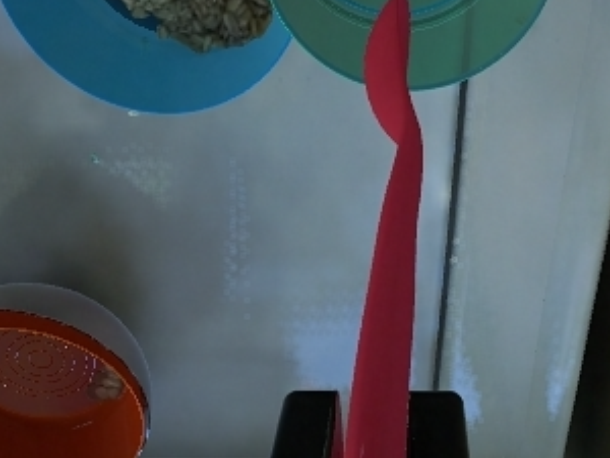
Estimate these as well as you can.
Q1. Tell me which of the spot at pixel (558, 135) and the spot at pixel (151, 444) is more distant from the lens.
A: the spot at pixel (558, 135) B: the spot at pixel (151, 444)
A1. B: the spot at pixel (151, 444)

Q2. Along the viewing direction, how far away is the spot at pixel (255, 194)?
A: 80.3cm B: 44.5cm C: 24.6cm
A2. B: 44.5cm

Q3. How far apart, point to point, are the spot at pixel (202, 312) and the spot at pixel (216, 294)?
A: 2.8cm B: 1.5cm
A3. B: 1.5cm

